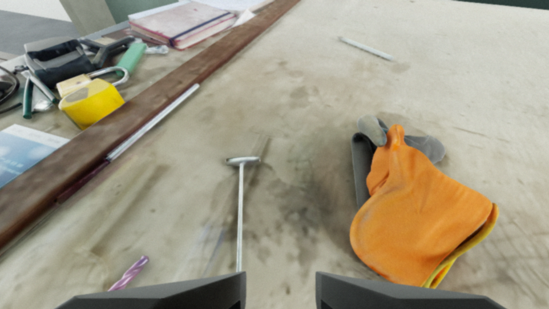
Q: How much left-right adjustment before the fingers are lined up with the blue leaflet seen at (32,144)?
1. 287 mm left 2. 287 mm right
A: 1
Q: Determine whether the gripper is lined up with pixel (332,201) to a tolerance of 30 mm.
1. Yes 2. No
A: 2
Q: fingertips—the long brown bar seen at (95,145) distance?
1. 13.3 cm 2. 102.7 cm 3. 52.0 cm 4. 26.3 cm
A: 4
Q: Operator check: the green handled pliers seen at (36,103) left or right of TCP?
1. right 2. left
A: 2
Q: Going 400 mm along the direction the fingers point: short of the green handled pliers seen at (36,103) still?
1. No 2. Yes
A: 1
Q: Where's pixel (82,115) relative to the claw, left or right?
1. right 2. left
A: 2
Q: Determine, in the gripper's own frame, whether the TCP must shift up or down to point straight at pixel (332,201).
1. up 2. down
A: 1
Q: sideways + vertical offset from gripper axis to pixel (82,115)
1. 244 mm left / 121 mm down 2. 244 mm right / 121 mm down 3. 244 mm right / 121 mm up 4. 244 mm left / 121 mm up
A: 4
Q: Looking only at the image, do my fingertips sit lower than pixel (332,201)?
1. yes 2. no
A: 1
